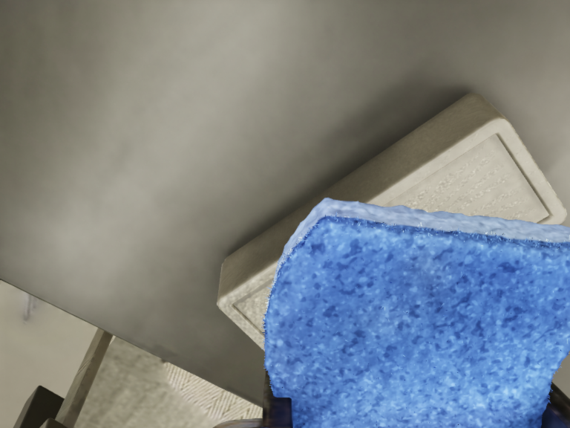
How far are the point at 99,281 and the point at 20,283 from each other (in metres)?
0.035

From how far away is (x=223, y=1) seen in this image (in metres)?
0.201

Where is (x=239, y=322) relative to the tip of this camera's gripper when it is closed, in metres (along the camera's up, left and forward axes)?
(0.007, 0.049, 0.063)

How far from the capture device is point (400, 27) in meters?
0.205

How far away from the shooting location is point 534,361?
130 millimetres

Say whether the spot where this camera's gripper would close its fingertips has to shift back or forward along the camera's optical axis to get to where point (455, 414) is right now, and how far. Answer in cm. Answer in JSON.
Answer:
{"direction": "back", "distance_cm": 2.9}

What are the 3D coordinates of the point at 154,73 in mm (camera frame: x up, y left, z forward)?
(51, 48, 214)

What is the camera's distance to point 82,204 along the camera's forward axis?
240 mm

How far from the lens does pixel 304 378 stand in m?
0.133

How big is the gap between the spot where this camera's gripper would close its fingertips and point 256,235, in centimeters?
10.1

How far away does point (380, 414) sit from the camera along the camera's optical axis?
5.42 inches

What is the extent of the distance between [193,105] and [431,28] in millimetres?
91

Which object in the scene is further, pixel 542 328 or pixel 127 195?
pixel 127 195

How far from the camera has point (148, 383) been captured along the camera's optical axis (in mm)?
1268

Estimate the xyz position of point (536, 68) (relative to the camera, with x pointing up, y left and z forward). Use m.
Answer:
(0.053, -0.091, 0.211)

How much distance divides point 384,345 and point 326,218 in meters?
0.033

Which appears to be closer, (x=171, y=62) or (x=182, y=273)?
(x=171, y=62)

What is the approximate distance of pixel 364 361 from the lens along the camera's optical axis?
5.16 inches

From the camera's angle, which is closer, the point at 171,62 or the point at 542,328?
the point at 542,328

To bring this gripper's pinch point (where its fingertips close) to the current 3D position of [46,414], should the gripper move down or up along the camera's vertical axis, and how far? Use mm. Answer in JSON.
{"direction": "down", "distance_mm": 56}

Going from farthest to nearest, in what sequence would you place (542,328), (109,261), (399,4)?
(109,261) → (399,4) → (542,328)

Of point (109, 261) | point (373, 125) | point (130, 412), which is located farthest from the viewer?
point (130, 412)

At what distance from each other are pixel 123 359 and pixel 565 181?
3.758 ft

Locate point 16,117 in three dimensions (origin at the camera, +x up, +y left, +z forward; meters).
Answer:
(0.037, 0.102, 0.222)

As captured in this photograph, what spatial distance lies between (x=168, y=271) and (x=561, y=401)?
168 millimetres

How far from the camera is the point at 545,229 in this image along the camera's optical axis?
0.423 ft

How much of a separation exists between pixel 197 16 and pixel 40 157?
0.279 ft
